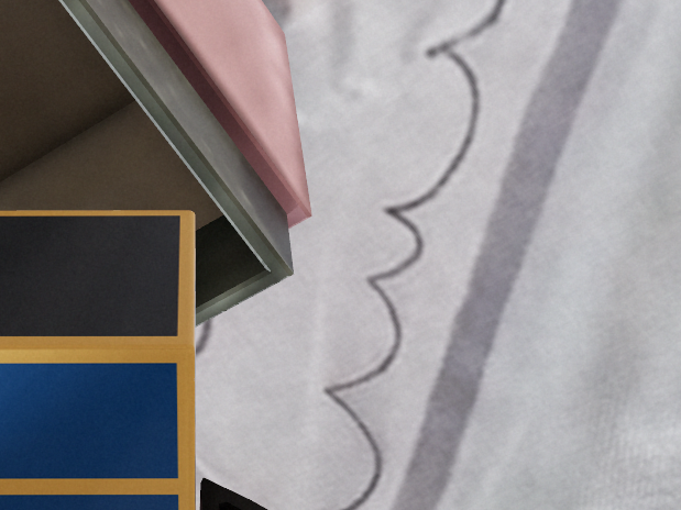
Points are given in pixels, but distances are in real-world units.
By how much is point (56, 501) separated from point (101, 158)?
80 mm

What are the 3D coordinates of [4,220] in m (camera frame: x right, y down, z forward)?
(-0.028, -0.003, 0.109)

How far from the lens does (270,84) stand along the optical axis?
6.25 inches

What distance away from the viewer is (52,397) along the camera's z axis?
98 mm

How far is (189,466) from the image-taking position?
103mm

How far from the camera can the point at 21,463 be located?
10.1 centimetres

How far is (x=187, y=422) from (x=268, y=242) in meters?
0.034

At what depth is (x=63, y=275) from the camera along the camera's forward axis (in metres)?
0.103

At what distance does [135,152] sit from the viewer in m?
0.172

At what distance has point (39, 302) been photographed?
100 mm

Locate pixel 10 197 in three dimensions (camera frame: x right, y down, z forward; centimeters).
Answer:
(-4.6, -0.8, 18.4)

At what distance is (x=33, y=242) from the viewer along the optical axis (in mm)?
106

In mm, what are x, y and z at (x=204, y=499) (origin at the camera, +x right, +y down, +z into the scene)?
(-12, 22, 122)

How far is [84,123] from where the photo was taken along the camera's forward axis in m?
0.186
